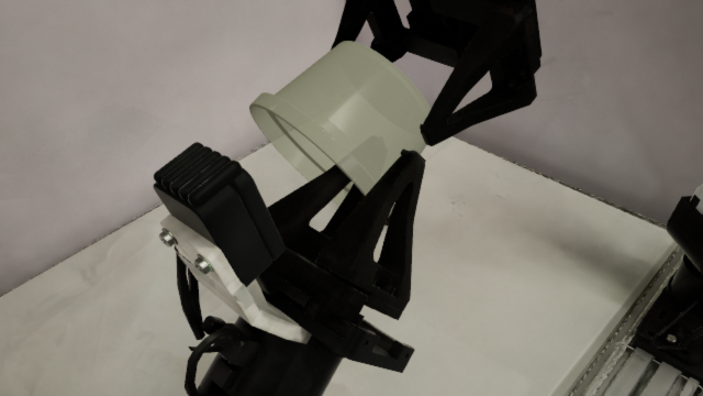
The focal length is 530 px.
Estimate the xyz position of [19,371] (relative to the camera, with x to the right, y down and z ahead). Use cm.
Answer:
(-45.3, 23.6, 71.7)

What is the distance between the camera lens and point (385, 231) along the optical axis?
85.1 cm

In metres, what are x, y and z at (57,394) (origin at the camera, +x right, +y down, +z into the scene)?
(-0.382, 0.255, 0.684)

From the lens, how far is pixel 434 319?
71.3cm

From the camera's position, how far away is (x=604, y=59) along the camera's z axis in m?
0.793

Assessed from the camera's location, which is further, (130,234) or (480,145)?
(480,145)

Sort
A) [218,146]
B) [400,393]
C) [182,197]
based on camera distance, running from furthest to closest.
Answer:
[218,146] → [400,393] → [182,197]

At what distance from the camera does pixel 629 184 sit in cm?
87.3

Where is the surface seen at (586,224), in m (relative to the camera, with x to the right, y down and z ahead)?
(0.365, 0.042, 0.818)

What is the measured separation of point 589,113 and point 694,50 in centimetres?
18.3

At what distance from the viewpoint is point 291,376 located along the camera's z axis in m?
0.243

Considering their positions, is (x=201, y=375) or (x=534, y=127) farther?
(x=534, y=127)

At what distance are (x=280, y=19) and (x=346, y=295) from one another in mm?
897

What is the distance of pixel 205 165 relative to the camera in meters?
0.191

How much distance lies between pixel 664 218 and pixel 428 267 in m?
0.410

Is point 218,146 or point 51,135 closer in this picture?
point 51,135

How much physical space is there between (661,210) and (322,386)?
798 millimetres

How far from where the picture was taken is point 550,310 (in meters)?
0.705

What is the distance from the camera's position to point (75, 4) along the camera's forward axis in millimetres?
759

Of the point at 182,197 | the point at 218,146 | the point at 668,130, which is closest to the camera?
the point at 182,197

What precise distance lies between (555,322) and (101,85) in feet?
2.491

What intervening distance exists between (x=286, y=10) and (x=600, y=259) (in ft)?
2.348

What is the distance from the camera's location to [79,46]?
2.579 ft
